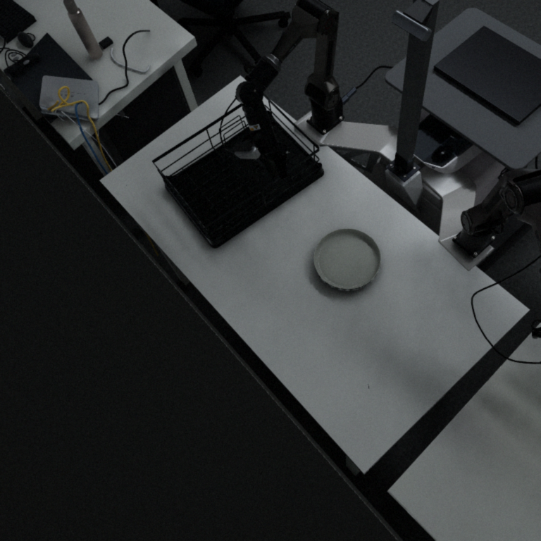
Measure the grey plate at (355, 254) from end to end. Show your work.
Real size ≈ 18.5 cm
Endpoints: (313, 258), (381, 258)
Size in pixels = 381 - 313 = 68 px
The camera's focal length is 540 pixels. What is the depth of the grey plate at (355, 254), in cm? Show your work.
Distance = focal length × real size / size in pixels = 540 × 18.5 / 68 = 146.9 cm
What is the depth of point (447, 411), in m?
2.04
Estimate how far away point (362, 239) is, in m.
1.53
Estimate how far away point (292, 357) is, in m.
1.43
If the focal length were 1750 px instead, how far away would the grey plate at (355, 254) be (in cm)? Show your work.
Distance = focal length × real size / size in pixels = 1750 × 18.5 / 68 = 476.1 cm
